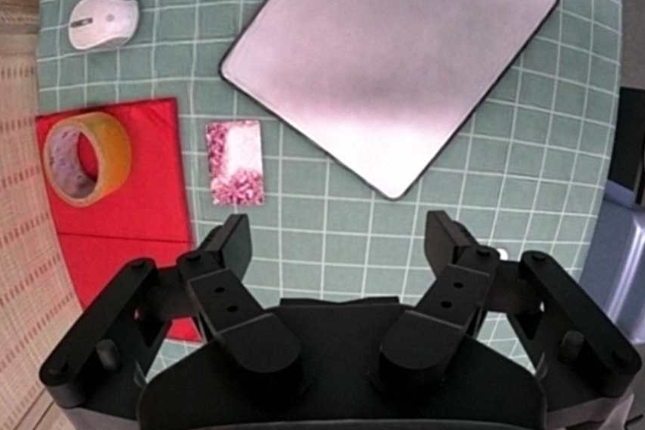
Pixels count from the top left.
How far is the pink card seen at x=223, y=138 displaced sideways from the gripper fingers?
A) 11.2 cm to the right B) 11.2 cm to the left
Answer: B) 11.2 cm to the left
I need the offset from my fingertips to the silver-grey rounded rectangle seen at x=374, y=10 along my own left/right, up/down and forward/back axes.
A) 3.6 cm to the left / 13.3 cm up / 18.9 cm forward B) 3.6 cm to the left / 13.3 cm down / 18.9 cm forward C) 3.6 cm to the right / 13.3 cm down / 18.9 cm forward D) 3.6 cm to the right / 13.3 cm up / 18.9 cm forward
Answer: D) 3.6 cm to the right / 13.3 cm up / 18.9 cm forward
Sideways and up-down adjustment to point the claw at the white computer mouse seen at x=111, y=14?
A) 22.3 cm to the left / 15.1 cm up B) 22.3 cm to the right / 15.1 cm up C) 22.3 cm to the right / 15.1 cm down D) 22.3 cm to the left / 15.1 cm down
Answer: A) 22.3 cm to the left / 15.1 cm up
how far left or right do the fingers have to go to be in line with the yellow tape roll seen at x=71, y=171
A) 30.7 cm to the right B) 30.7 cm to the left
Answer: B) 30.7 cm to the left
